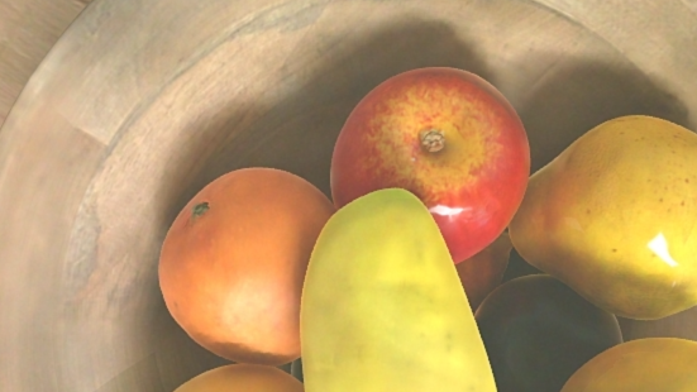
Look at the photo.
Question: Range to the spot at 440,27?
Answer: 10.6 inches

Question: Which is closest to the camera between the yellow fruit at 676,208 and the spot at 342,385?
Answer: the spot at 342,385

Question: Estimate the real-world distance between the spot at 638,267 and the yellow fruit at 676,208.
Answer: 0.9 inches

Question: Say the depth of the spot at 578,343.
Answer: 10.0 inches

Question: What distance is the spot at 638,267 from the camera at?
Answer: 9.1 inches

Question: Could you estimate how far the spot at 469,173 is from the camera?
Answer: 9.0 inches

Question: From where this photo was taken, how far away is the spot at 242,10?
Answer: 9.5 inches

